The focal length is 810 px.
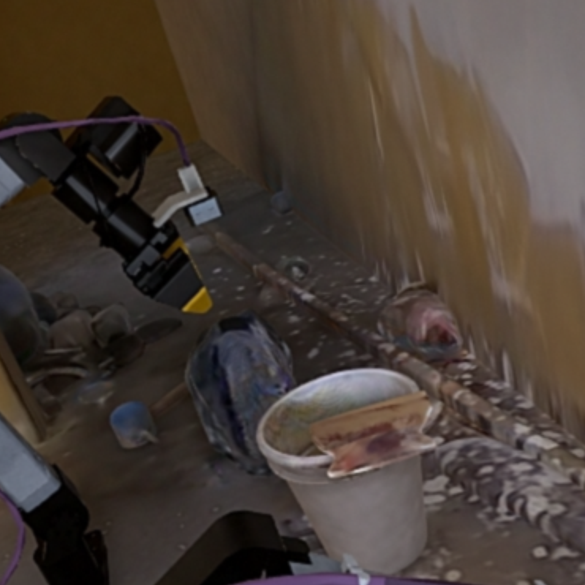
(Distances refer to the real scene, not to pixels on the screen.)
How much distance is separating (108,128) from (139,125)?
0.03m

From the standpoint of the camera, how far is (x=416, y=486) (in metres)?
0.85

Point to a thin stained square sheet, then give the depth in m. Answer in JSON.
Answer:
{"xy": [386, 426], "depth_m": 0.790}

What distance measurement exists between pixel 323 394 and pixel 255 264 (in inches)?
40.15

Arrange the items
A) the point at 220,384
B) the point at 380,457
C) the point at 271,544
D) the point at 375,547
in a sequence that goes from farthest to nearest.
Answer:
the point at 220,384 → the point at 375,547 → the point at 380,457 → the point at 271,544

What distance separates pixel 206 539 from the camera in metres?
0.34

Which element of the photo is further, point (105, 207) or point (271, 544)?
point (105, 207)

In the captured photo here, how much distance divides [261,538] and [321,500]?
50.8 centimetres

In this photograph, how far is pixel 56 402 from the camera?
1558mm

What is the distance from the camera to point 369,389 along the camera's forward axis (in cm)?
93.1

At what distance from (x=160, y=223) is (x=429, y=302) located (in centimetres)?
55.3

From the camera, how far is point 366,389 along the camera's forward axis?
93.3 centimetres

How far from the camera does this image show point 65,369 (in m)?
1.67

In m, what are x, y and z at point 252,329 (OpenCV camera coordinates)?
(-0.053, 0.050, 1.074)

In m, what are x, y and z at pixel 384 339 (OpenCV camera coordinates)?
(0.157, 0.080, 1.361)

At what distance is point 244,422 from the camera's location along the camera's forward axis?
3.486ft

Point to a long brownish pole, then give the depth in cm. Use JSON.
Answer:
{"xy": [500, 427], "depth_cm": 102.5}

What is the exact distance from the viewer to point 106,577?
100.9 centimetres
